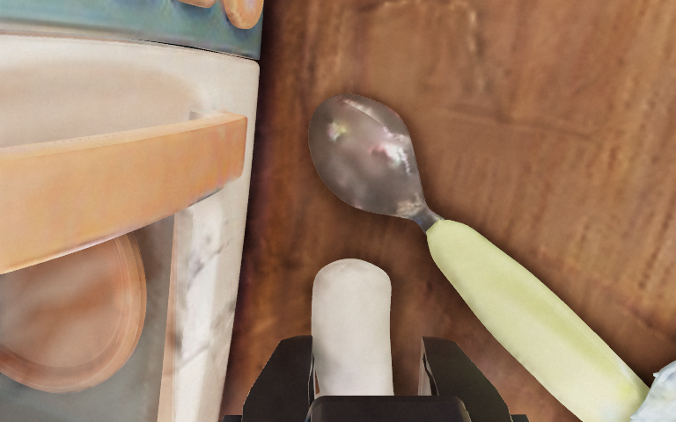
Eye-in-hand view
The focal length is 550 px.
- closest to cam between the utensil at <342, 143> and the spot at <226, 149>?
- the spot at <226, 149>
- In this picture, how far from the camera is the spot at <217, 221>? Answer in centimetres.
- approximately 17.4cm
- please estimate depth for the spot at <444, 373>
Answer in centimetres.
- approximately 14.7cm
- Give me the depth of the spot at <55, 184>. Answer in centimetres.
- approximately 8.7cm
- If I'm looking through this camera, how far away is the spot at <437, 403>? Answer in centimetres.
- approximately 10.0cm
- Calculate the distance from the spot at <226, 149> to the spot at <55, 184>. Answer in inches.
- approximately 2.2in
